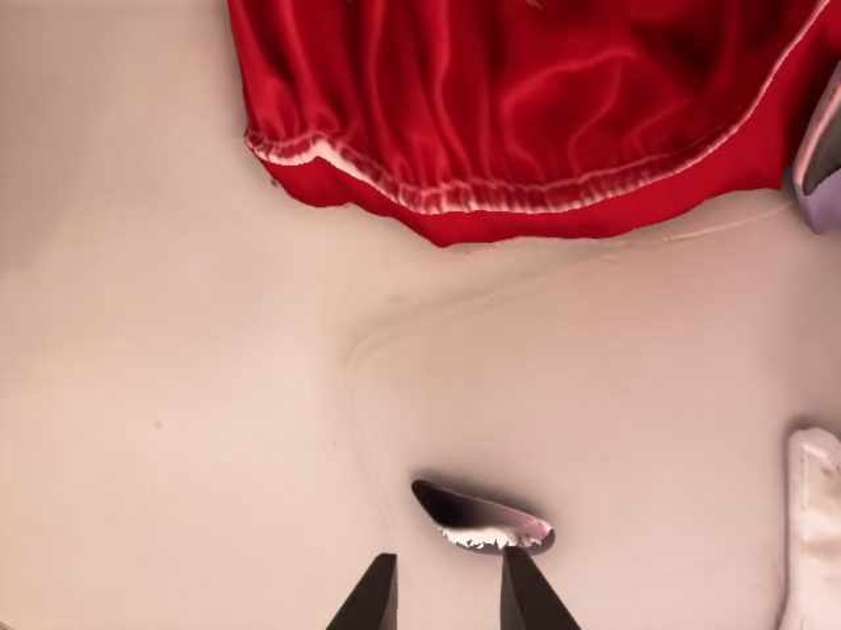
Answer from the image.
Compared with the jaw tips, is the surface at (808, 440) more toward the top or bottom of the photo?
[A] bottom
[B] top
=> B
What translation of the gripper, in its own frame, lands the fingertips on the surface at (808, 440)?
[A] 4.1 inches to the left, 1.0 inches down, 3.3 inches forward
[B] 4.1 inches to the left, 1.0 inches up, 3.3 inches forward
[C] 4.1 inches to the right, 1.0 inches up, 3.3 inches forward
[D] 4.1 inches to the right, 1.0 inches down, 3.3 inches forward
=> D
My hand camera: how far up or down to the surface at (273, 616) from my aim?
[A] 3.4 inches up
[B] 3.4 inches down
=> B
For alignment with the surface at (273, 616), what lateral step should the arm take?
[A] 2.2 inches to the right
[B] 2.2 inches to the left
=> B
